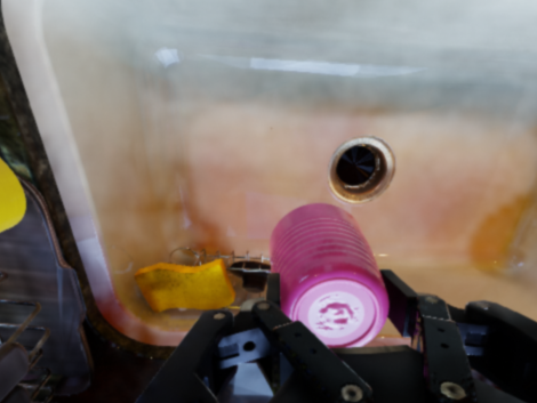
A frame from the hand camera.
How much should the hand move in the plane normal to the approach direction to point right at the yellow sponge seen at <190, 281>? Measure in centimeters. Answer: 14.4 centimetres to the left and 8.0 centimetres down
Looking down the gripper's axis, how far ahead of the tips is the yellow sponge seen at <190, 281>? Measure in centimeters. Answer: 18.4 centimetres
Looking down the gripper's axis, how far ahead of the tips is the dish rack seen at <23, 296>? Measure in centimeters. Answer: 12.5 centimetres
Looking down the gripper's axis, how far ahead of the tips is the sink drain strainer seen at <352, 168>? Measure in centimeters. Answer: 38.2 centimetres
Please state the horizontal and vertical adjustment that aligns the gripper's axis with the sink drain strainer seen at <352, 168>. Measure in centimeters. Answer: 11.9 centimetres to the right and 5.9 centimetres up
